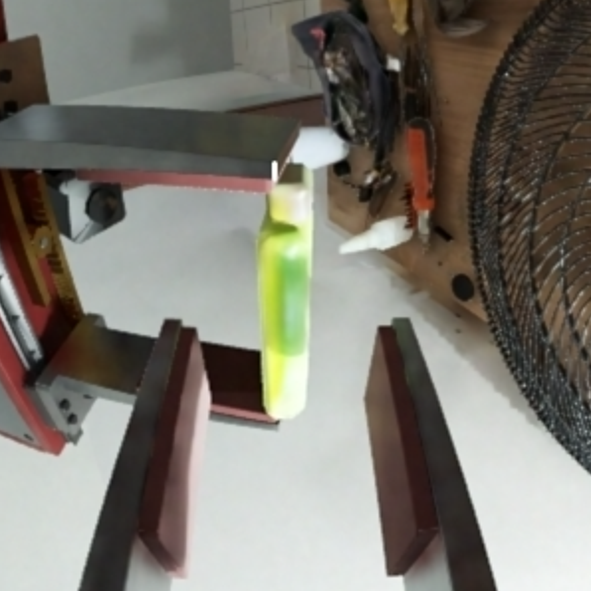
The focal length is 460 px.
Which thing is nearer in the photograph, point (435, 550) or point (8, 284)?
point (435, 550)

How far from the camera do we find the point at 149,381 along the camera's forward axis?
73 millimetres

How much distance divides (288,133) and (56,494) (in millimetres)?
502

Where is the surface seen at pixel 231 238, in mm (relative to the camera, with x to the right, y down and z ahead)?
(-125, -109, 881)

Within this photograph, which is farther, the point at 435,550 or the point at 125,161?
the point at 125,161

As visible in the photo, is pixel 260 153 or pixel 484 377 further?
pixel 484 377

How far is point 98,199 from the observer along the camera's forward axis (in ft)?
0.459

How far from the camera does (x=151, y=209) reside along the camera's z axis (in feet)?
3.302

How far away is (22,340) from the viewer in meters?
0.125

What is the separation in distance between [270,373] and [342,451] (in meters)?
0.415

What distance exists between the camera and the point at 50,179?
13.5 centimetres

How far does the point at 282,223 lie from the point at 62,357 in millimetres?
94

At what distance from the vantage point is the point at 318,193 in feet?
3.439

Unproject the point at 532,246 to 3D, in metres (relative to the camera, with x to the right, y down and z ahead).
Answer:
(0.206, -0.040, 0.362)

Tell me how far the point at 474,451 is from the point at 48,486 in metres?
0.481

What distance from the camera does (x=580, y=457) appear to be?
0.393 metres

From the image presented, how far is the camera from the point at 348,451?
48.9cm
